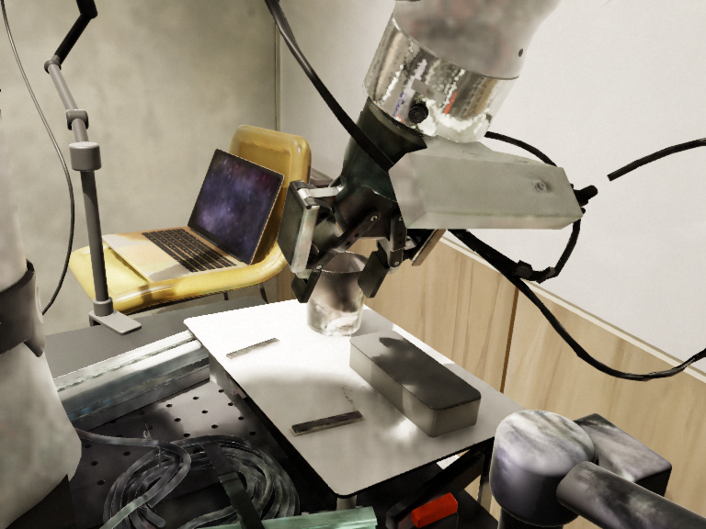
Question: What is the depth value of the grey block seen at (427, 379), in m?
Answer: 0.50 metres

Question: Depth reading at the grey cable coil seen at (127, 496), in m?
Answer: 0.45 metres

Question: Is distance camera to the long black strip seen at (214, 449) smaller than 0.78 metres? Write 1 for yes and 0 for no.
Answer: 1

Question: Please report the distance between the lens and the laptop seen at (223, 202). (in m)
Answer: 1.41 metres

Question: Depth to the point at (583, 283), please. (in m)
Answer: 0.79 metres

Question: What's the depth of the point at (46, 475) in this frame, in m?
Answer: 0.38 metres

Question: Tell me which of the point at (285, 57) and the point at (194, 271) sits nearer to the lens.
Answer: the point at (194, 271)

